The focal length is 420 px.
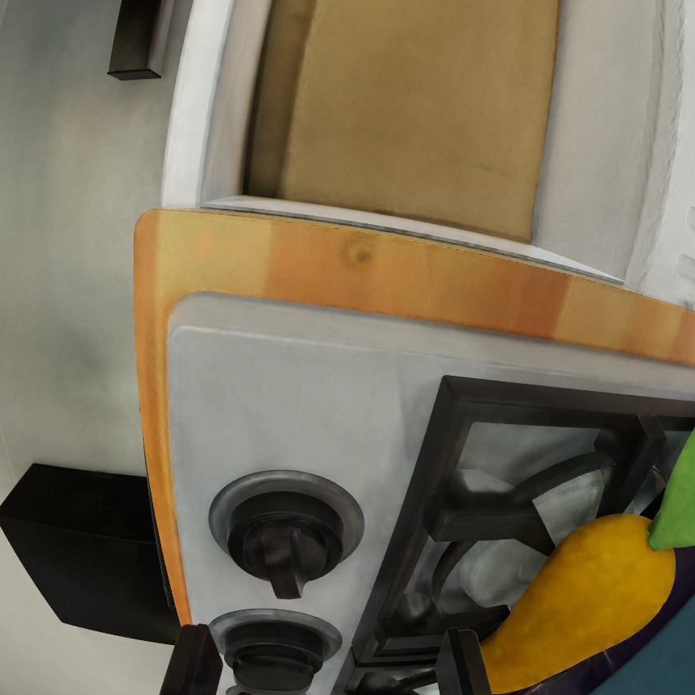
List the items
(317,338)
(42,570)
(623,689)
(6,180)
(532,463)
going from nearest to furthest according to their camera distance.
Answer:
(317,338) < (532,463) < (623,689) < (6,180) < (42,570)

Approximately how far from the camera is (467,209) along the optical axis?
19.3 centimetres

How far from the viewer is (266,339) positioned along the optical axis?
10.0 centimetres

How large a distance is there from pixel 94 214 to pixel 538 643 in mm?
775

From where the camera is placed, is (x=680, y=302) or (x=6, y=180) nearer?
(x=680, y=302)

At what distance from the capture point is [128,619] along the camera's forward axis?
29.32 inches

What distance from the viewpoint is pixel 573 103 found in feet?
0.543

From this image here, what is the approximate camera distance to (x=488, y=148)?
7.28 inches

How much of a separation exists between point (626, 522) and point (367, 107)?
0.613 ft

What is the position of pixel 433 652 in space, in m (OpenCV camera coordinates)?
(0.038, 0.135, 0.150)

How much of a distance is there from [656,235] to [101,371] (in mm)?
837

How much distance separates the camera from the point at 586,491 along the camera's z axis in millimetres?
122

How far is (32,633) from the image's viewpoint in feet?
3.641

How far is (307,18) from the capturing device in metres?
0.143

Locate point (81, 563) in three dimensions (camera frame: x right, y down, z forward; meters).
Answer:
(-0.542, 0.442, 0.662)

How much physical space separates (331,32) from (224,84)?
0.254 feet

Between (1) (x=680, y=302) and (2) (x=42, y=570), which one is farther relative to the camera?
(2) (x=42, y=570)
